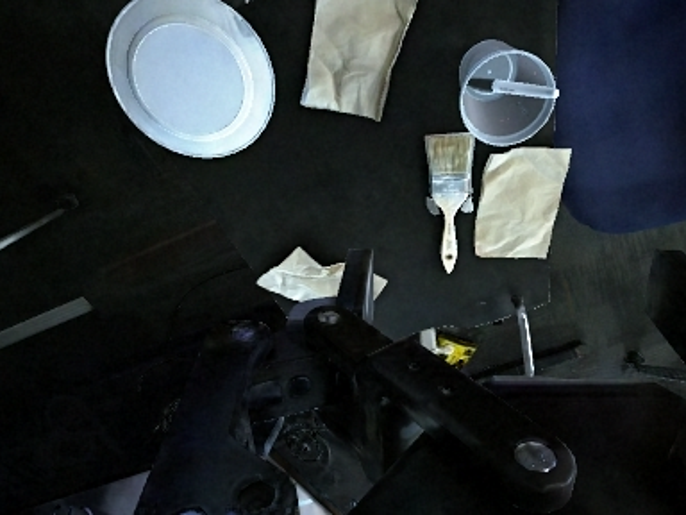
Which would the camera see as farther away: the tan napkin at pixel x=347, y=52 or pixel x=554, y=354? pixel x=554, y=354
Does the camera see pixel x=202, y=390 at a greater distance than the paint brush at pixel x=443, y=163? No
Work out how far the white plate at pixel x=154, y=47 is from the camera's viewpoint. Report lengths in centimeters. Leave out the unit. 59.2
Where along the depth axis is pixel x=122, y=367, counting from the camera in centimeters? Leave out the unit. 190.5
What's the distance to pixel x=111, y=67 from the camera position in centimeters? Leave out the unit. 61.7
From the camera's point of view, is pixel x=536, y=412 or pixel x=649, y=328 farther away? pixel x=649, y=328
